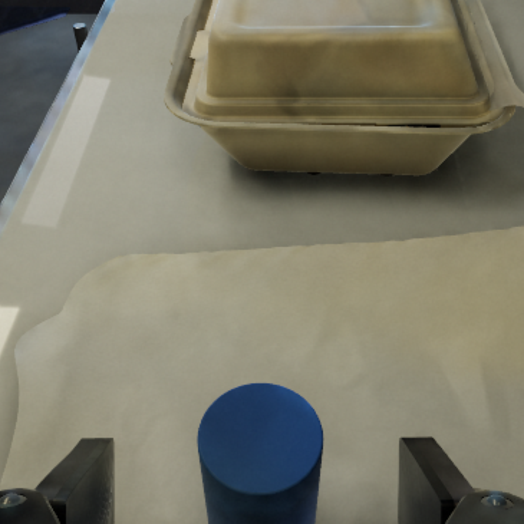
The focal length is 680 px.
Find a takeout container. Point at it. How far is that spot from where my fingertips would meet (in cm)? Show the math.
Where the fingertips would meet: at (258, 468), depth ≈ 16.3 cm
Takeout container: at (435, 73), depth ≈ 27.7 cm
Forward = object depth - fingertip depth = 27.7 - 16.3 = 11.4 cm
Right of the fingertips ≈ 7.1 cm
Down from the fingertips ≈ -12.4 cm
Straight-line distance = sqrt(forward^2 + right^2 + down^2) = sqrt(11.4^2 + 7.1^2 + (-12.4)^2) = 18.3 cm
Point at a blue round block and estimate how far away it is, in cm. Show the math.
Location: (272, 484)
Edge pixels: (198, 453), (322, 453)
Span in the image = 322 - 198 = 124 px
True span ≈ 2.8 cm
Distance = focal length * true span / span in the image = 680 * 2.8 / 124 = 15.4 cm
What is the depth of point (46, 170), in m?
0.33
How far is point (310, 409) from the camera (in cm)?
15.8
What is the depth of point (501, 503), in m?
0.11
